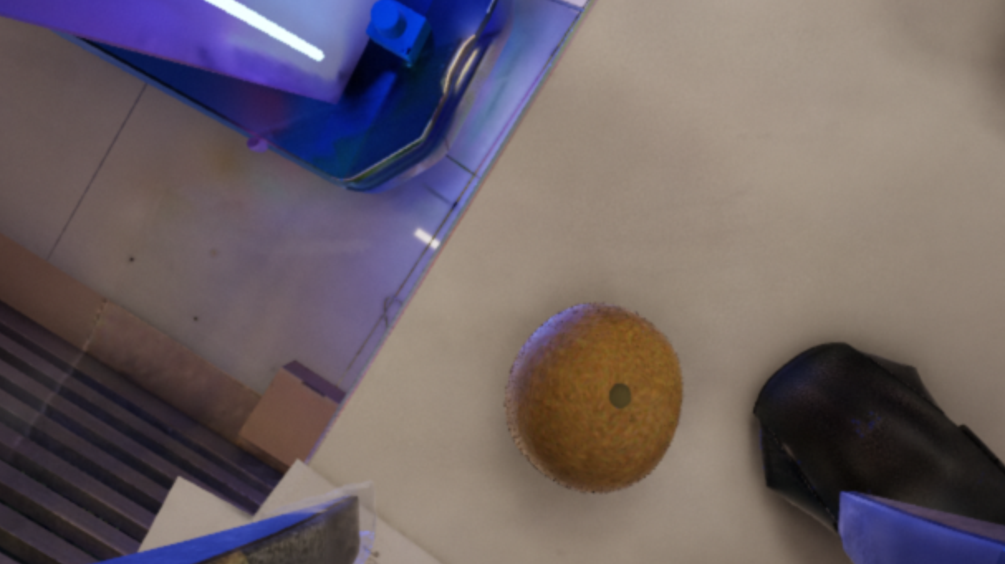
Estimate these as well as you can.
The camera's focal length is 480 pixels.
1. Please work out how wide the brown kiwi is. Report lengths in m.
around 0.049 meters
